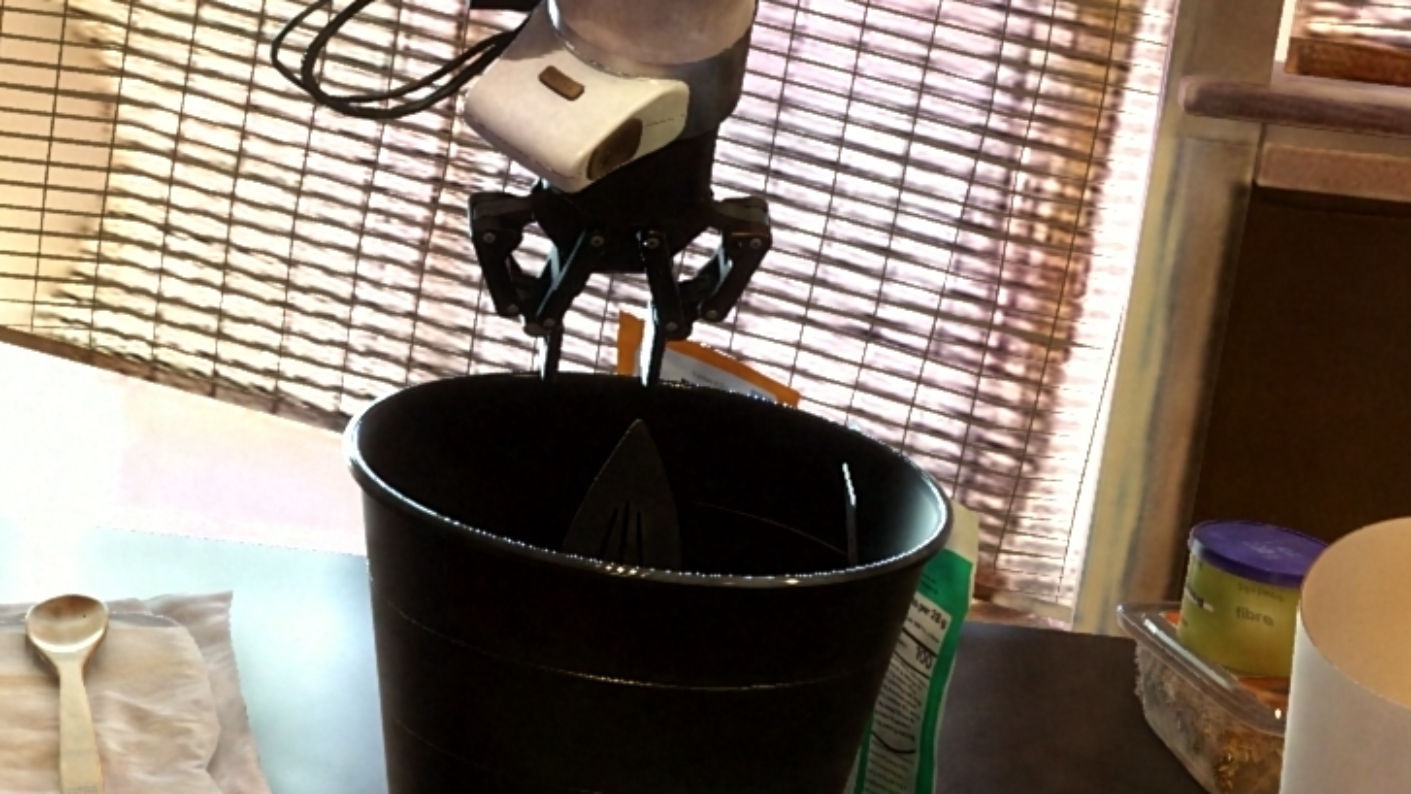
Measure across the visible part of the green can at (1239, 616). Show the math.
True span ~ 5.4 cm
Endpoints: (1225, 665), (1251, 580)
Apparent span = sqrt((1251 - 1225)**2 + (665 - 580)**2) = 89 px
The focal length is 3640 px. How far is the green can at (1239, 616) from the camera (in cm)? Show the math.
Depth = focal length * true span / apparent span = 3640 * 5.4 / 89 = 220.9 cm
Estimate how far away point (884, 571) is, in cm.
157.6
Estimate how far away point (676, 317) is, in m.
1.682
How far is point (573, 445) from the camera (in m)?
1.788
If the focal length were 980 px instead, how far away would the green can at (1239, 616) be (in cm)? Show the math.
Depth = focal length * true span / apparent span = 980 * 5.4 / 89 = 59.5 cm
